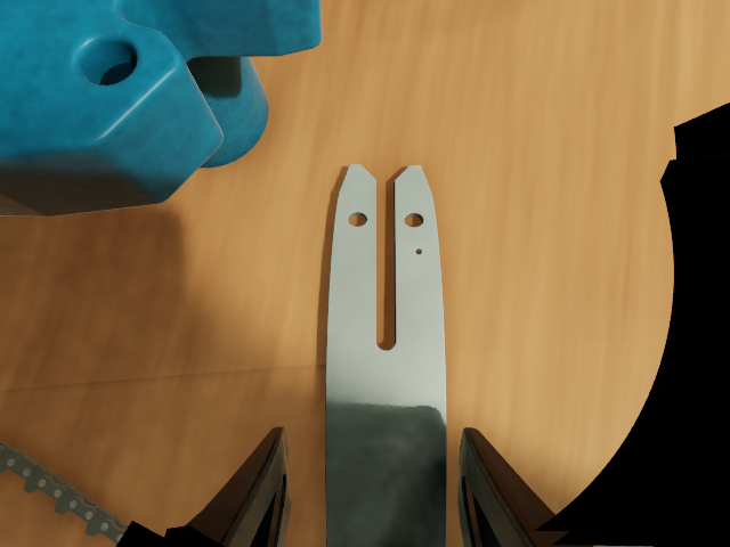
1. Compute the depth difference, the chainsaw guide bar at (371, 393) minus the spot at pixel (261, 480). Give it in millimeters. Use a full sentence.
Measured from the camera, the chainsaw guide bar at (371, 393) sits behind the spot at pixel (261, 480) by 37 mm.
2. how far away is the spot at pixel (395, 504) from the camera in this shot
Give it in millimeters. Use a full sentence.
The depth of the spot at pixel (395, 504) is 112 mm.
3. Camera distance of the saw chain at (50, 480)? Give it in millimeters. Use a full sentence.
The estimated depth of the saw chain at (50, 480) from the camera is 116 mm.
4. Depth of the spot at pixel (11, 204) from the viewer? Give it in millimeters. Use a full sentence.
The range from the camera to the spot at pixel (11, 204) is 60 mm.
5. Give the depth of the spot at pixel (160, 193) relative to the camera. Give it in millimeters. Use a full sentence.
The camera's distance to the spot at pixel (160, 193) comes out to 65 mm.
